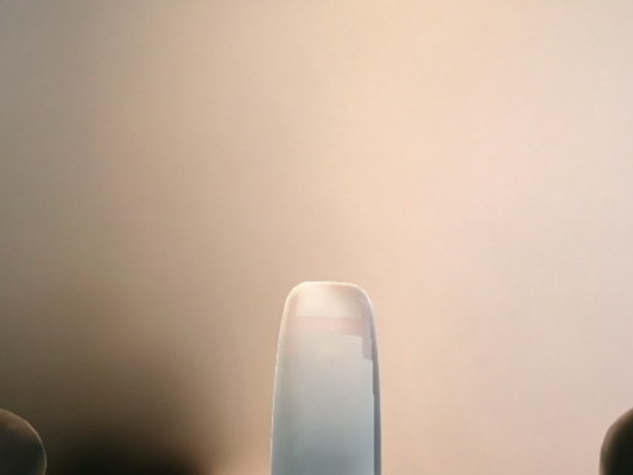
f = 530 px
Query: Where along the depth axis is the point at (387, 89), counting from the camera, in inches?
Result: 42.0 in.
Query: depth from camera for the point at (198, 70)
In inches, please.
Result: Approximately 46.9 in.
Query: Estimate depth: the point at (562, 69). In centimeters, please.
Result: The camera is 98.8 cm from the point at (562, 69).
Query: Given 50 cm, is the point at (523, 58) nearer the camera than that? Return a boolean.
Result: False
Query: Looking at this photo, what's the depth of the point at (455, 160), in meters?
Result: 1.001 m, roughly.
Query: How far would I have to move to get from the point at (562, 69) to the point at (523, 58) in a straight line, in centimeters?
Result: They're about 7.5 cm apart.
